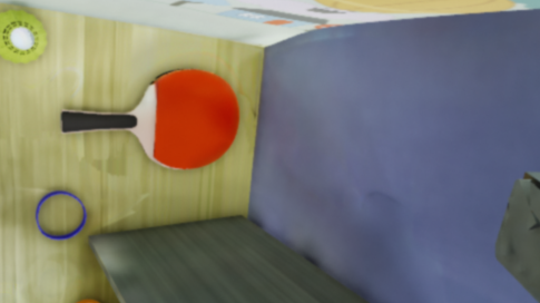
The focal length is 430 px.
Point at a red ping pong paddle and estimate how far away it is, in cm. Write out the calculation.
Location: (180, 128)
Edge pixels: (60, 119), (239, 119)
Size in pixels = 239 - 60 = 179 px
True size ≈ 26.3 cm
Distance from the camera = focal length × true size / size in pixels = 430 × 26.3 / 179 = 63.2 cm
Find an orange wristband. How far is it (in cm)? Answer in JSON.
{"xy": [90, 301], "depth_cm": 64.2}
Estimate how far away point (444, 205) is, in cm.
41.3
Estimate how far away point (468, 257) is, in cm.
39.9
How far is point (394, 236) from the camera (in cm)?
47.7
